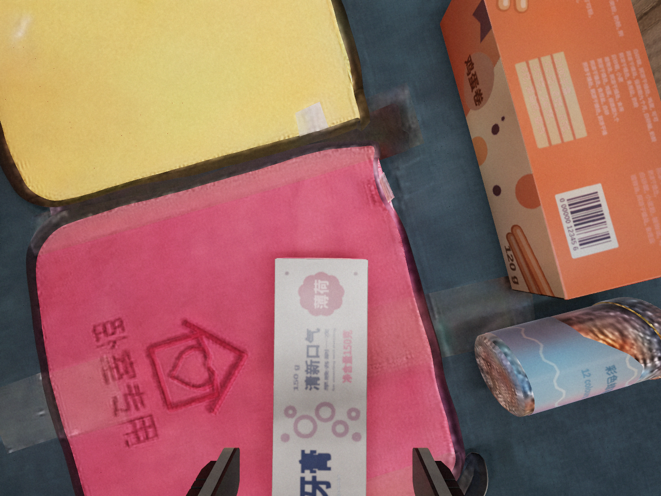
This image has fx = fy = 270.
Question: What is the true 3D distance from the spot at (102, 22) to the toothpaste box at (306, 434)? A rough figure will do.
Answer: 14 inches

Question: What's the camera depth reading for the toothpaste box at (306, 434)? A rough figure will do.
Answer: 7 inches

Question: I'd like to know the distance between the spot at (138, 358) and the spot at (616, 56). A rough figure will do.
Answer: 15 inches

Question: For this image, determine the depth of the spot at (138, 358). A rough figure will do.
Answer: 8 inches

Question: I want to know how far the spot at (180, 382) is from the camera. A rough figure will do.
Answer: 8 inches

Question: How much distance separates the camera from the spot at (494, 121)? A rough figure will do.
Answer: 8 inches

Question: quick q: the spot at (102, 22) farther from cam than the spot at (616, 56)? Reply YES or NO.
Answer: YES

